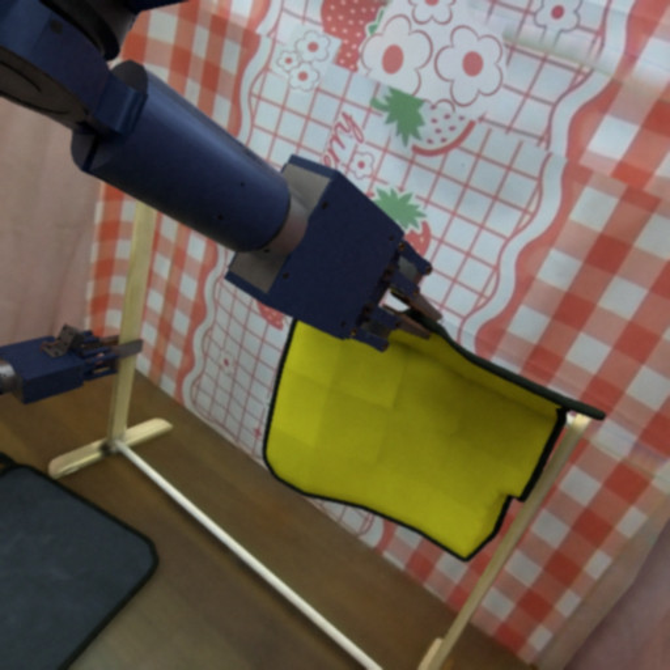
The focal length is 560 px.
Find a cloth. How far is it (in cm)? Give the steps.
Position in the image: (374, 435)
Edge pixels: (277, 369), (539, 477)
Span in pixels = √((539 - 277)² + (477 - 369)²) = 283 px
Physical span ≈ 28.2 cm
Depth = focal length × physical span / span in pixels = 560 × 28.2 / 283 = 55.8 cm
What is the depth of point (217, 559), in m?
0.80
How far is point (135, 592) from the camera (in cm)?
71.5
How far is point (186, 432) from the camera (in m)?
1.02
